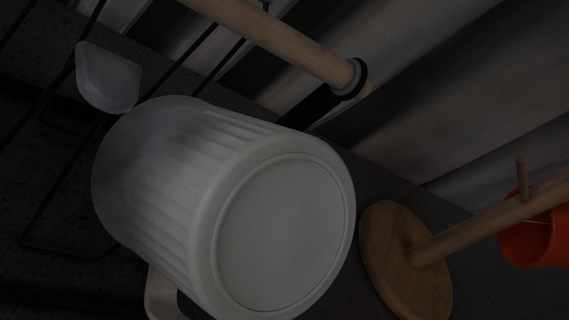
the cup rack at (x=100, y=77) distance from lens = 15.7 centimetres
the wooden mug tree at (x=390, y=257) depth from viewpoint = 48.9 centimetres
the white mug at (x=247, y=253) camera depth = 18.3 centimetres
the surface at (x=68, y=133) depth (from camera) = 31.7 centimetres
point-to-point distance the cup rack at (x=100, y=77)–the white mug at (x=247, y=253) = 7.5 centimetres
lens-to-surface at (x=36, y=138) distance = 31.6 centimetres
the surface at (x=375, y=108) distance from viewpoint = 57.4 centimetres
